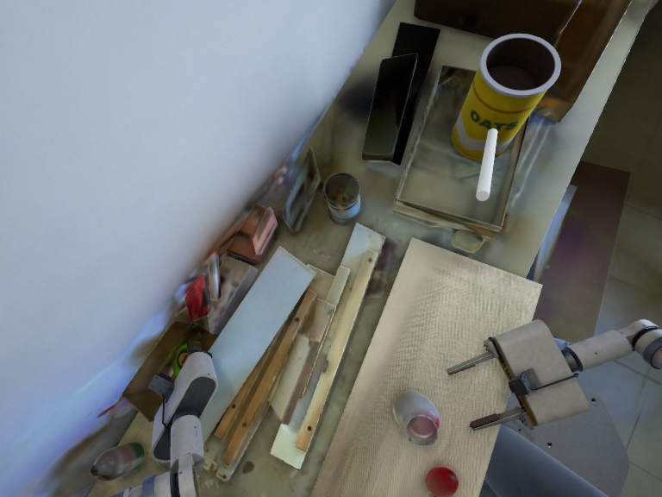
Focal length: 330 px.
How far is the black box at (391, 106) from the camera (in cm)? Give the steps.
Actual size ≈ 8.0 cm
Endpoints: (372, 102), (405, 109)
Size in the image = √((405 − 372)² + (109 − 102)²) = 34 px
Distance = focal length × actual size / size in the image = 330 × 8.0 / 34 = 77.6 cm
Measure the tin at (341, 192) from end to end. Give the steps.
Actual size ≈ 11.2 cm
Endpoints: (339, 171), (344, 219)
Size in the image = √((344 − 339)² + (219 − 171)²) = 48 px
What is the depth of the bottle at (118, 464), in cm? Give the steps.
Actual size ≈ 5.9 cm
Endpoints: (111, 447), (123, 476)
Size in the image = √((123 − 111)² + (476 − 447)²) = 31 px
Distance = focal length × actual size / size in the image = 330 × 5.9 / 31 = 62.8 cm
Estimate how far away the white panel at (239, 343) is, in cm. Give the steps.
Actual size ≈ 9.4 cm
Endpoints: (221, 332), (260, 357)
Size in the image = √((260 − 221)² + (357 − 332)²) = 46 px
Distance = focal length × actual size / size in the image = 330 × 9.4 / 46 = 67.4 cm
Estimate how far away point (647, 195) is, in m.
1.44
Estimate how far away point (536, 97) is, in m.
0.57
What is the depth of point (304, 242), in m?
0.77
